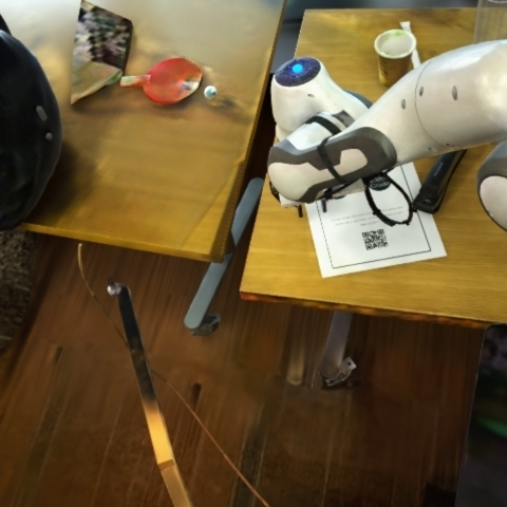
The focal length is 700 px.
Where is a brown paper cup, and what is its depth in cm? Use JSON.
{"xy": [395, 51], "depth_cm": 145.0}
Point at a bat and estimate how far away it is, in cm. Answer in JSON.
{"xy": [162, 78], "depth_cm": 160.1}
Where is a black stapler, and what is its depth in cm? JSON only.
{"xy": [432, 204], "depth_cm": 128.5}
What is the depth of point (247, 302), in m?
2.11
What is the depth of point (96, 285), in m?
2.26
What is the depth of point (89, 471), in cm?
194.5
